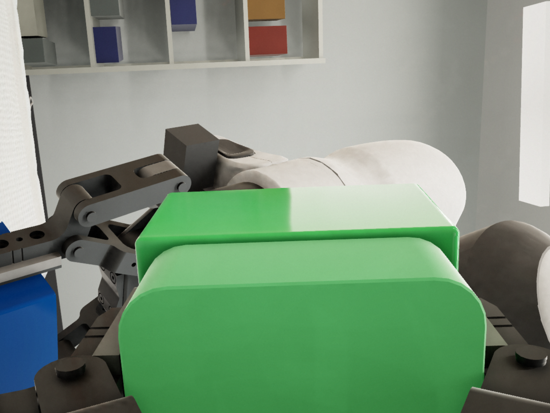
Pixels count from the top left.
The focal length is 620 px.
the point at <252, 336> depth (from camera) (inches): 3.9
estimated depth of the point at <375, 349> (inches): 4.0
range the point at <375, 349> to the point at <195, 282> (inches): 1.2
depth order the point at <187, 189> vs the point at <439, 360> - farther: point at <187, 189>
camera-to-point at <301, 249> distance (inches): 4.5
